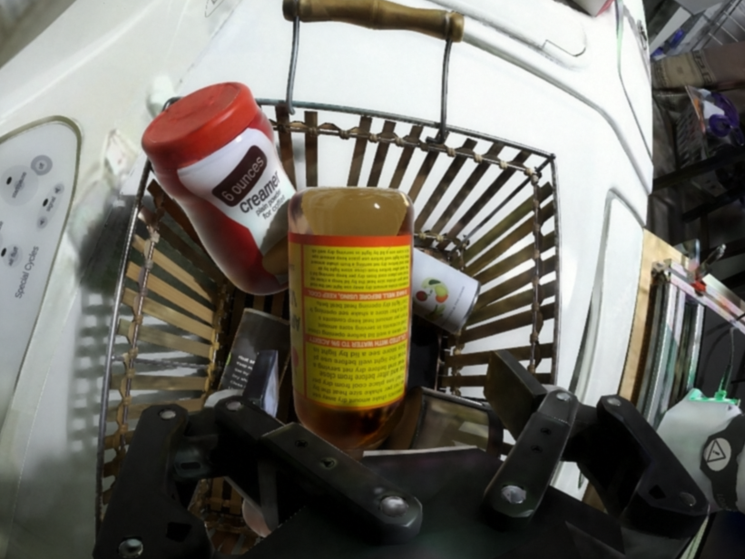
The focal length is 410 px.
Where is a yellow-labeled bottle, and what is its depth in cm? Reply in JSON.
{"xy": [338, 253], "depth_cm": 19.8}
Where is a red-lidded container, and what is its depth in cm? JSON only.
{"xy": [258, 197], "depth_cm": 21.1}
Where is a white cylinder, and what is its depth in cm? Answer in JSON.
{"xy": [457, 297], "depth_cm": 25.6}
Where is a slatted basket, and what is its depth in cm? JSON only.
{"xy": [324, 12], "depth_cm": 19.2}
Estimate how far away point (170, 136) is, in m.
0.182
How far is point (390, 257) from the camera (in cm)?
20.2
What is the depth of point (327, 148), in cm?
32.6
